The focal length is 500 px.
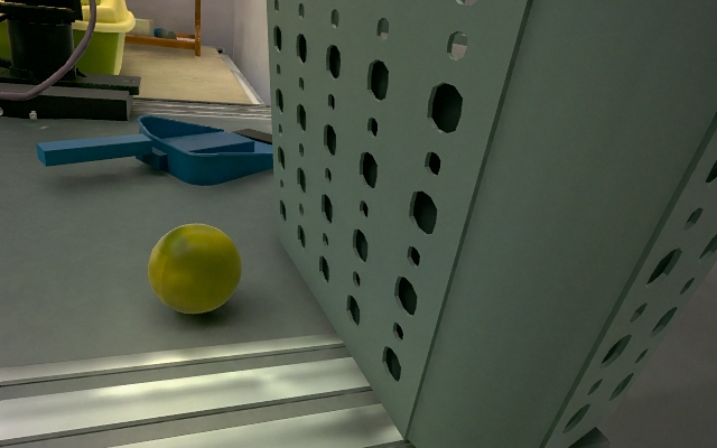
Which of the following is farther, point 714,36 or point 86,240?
point 86,240

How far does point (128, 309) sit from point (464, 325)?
173 mm

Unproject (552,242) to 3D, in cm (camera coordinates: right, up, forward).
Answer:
(4.7, -0.4, 12.1)

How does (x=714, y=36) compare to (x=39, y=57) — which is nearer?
(x=714, y=36)

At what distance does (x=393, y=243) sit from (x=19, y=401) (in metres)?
0.149

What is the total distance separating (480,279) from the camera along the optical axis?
0.137 meters

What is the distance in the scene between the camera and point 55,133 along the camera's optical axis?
47.5cm

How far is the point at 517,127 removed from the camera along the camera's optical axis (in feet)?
0.381

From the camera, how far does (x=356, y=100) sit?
18.9cm

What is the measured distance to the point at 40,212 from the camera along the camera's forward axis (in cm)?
32.4

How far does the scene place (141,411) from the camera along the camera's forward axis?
0.608ft

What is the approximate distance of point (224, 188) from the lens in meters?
0.404

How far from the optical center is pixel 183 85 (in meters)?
0.792

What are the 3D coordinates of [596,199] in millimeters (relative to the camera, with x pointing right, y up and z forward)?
(54, 5, 114)

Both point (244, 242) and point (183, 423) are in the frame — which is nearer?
point (183, 423)

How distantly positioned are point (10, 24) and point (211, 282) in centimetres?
48.9

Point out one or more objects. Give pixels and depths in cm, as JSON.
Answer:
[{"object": "blue dustpan", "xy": [98, 149], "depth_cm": 37.4}, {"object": "brown wooden rack", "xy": [177, 43], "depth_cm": 108.6}, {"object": "yellow ball", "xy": [208, 258], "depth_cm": 22.6}]

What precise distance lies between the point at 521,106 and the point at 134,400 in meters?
0.172
